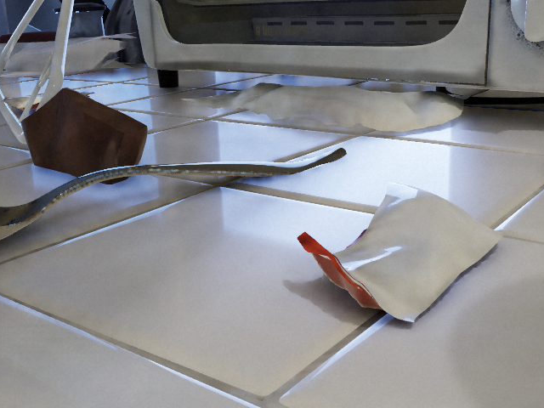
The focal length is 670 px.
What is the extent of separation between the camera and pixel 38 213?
0.22 m

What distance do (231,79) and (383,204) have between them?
453 millimetres

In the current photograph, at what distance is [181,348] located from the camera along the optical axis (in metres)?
0.15

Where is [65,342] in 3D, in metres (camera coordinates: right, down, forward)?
(-0.047, 0.031, 0.152)

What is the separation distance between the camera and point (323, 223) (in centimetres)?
22.3

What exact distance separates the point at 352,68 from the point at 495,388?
0.31 m

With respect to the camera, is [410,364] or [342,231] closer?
[410,364]

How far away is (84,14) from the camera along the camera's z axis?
0.76 meters

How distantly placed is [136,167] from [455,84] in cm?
20.5

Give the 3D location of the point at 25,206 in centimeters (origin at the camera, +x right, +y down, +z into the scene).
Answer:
(-8.4, 0.1, 22.9)

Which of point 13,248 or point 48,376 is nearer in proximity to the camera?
point 48,376

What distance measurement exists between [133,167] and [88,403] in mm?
133

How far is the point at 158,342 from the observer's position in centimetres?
15.1

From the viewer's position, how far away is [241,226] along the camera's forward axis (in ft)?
0.73

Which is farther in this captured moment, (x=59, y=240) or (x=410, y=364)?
(x=59, y=240)

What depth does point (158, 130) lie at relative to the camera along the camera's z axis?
39.8 cm

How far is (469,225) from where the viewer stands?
0.626 ft
